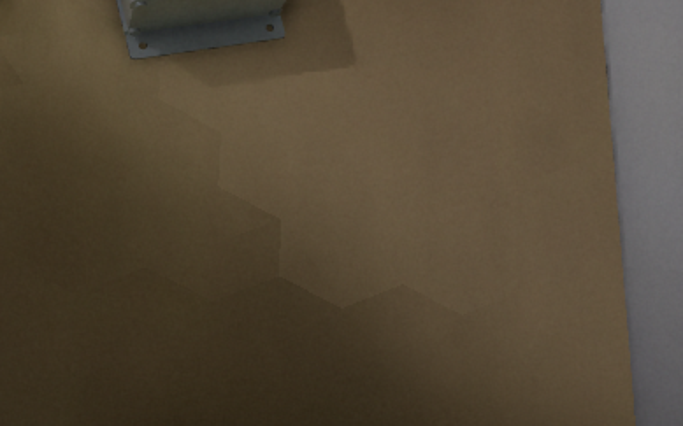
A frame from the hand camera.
**Question:** From the camera, how far is the spot at pixel (244,260) (metres)? No need to be exact. Leave out the unit.
**Answer:** 0.34

**Question:** At what distance from the camera does the spot at pixel (316,2) appear (metres)? No need to be exact. Leave out the unit.
**Answer:** 0.39

**Question:** The spot at pixel (527,213) closer than the spot at pixel (169,137)? True or false?
**Answer:** False

